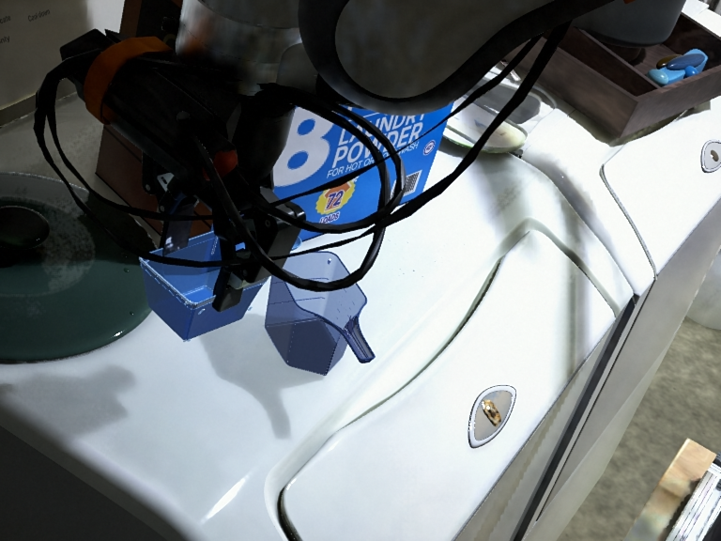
* **point-to-point distance the spot at (x=73, y=522)–the washing machine located at (x=527, y=342) (feet):** 1.6
* **the washing machine located at (x=527, y=342) depth value (feet):** 3.8
* **the spot at (x=629, y=392) distance from viewpoint (feet):** 6.2
* **nearer the camera, the spot at (x=73, y=522) or the spot at (x=513, y=1):** spot at (x=513, y=1)
* **depth order the spot at (x=138, y=471) vs the spot at (x=644, y=441) - farther:** spot at (x=644, y=441)
* **the spot at (x=637, y=466) depth from viewpoint (feet):** 8.0
* **the spot at (x=661, y=133) depth (from camera) (feet):** 5.0
